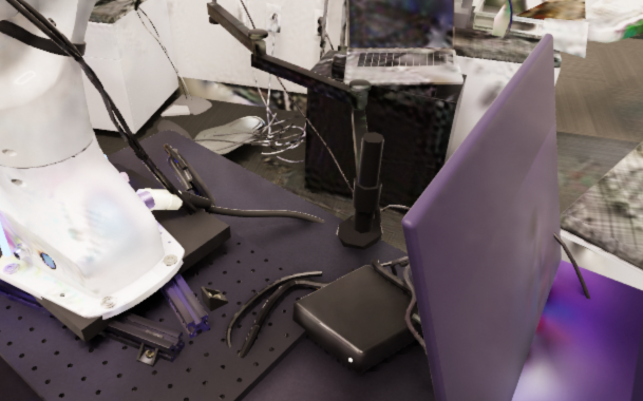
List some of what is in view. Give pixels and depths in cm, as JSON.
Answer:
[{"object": "small computer", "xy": [370, 306], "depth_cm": 62.9}]

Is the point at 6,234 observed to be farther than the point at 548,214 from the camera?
Yes

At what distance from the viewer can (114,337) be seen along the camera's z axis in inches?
23.73

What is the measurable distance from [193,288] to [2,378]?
0.722 feet

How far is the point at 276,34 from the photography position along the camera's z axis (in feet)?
8.202

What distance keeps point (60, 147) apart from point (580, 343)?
564 millimetres

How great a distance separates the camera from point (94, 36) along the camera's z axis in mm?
2137

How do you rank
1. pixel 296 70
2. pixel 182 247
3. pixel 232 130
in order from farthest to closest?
pixel 232 130
pixel 296 70
pixel 182 247

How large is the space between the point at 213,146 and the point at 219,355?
5.647 ft

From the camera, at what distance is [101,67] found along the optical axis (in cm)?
221.5

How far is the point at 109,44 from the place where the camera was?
84.52 inches

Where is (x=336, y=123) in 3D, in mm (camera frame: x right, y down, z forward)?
(53, -274, 1935)

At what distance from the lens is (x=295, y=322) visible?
0.638 meters

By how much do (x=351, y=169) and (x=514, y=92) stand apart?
1.609m

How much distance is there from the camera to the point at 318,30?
7.892ft

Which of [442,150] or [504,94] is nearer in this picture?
[504,94]

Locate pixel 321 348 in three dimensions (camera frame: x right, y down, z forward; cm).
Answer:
(0.0, 17.2, 62.5)

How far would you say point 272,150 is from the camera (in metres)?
2.419
